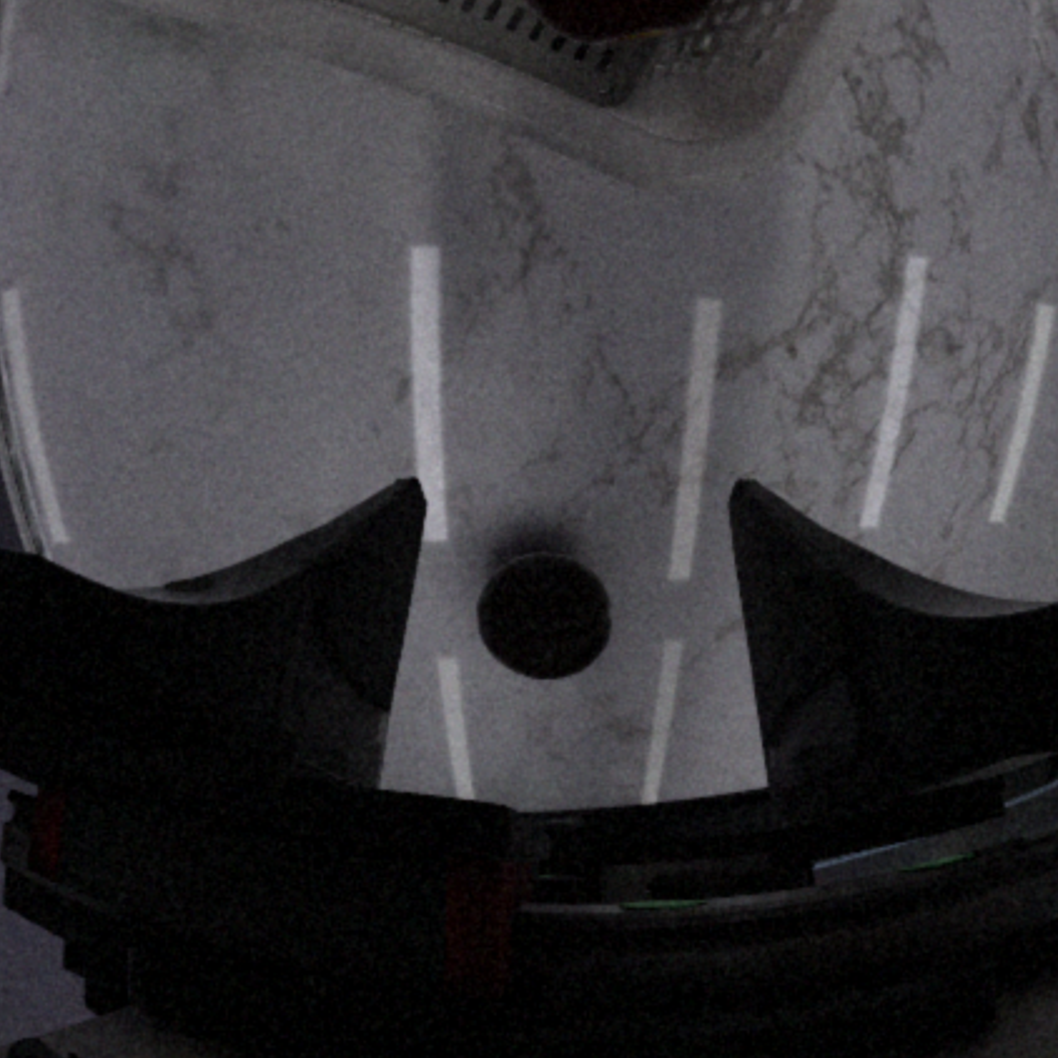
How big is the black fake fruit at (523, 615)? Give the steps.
Physical span: about 5.6 cm
Endpoints: (476, 615), (611, 615)
Span in the image = 611 - 476 = 135 px
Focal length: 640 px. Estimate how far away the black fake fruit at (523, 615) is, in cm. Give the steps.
Distance from the camera = focal length * physical span / span in the image = 640 * 5.6 / 135 = 26.5 cm
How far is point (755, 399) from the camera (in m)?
0.28
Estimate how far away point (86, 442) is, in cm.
23.2
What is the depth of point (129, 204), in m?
0.20
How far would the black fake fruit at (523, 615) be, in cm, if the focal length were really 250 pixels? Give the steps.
Distance from the camera = focal length * physical span / span in the image = 250 * 5.6 / 135 = 10.4 cm
